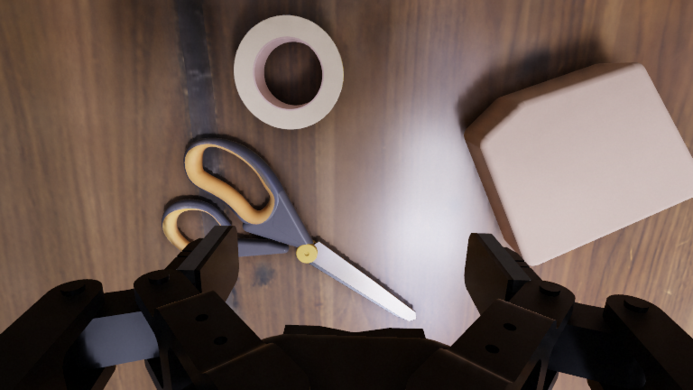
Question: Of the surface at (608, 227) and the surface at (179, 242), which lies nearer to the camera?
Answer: the surface at (608, 227)

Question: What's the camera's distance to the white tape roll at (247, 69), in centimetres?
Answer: 23.1 centimeters

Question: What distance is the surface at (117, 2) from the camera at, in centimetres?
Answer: 24.6 centimeters

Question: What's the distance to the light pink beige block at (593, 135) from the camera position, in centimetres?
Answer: 22.9 centimeters

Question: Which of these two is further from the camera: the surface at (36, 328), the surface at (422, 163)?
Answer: the surface at (422, 163)

